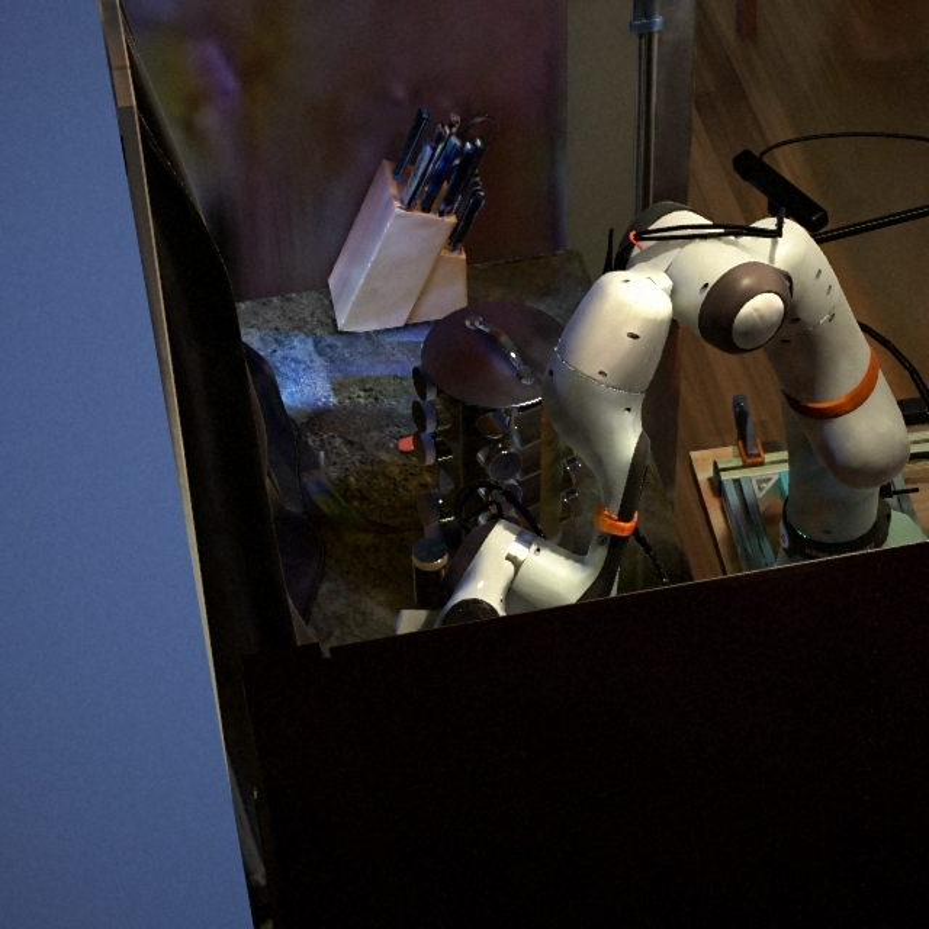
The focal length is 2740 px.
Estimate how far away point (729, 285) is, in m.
2.912
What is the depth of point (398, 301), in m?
3.794
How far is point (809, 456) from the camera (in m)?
3.298
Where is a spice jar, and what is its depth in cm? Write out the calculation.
Pixel: (501, 469)
Opposite edges: (491, 445), (512, 477)
Size in pixels = √((512 - 491)² + (477 - 445)²) = 38 px
True size ≈ 4.8 cm
Distance from the camera = focal length · true size / size in pixels = 2740 · 4.8 / 38 = 346.1 cm
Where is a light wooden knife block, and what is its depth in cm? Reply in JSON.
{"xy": [383, 288], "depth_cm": 377.2}
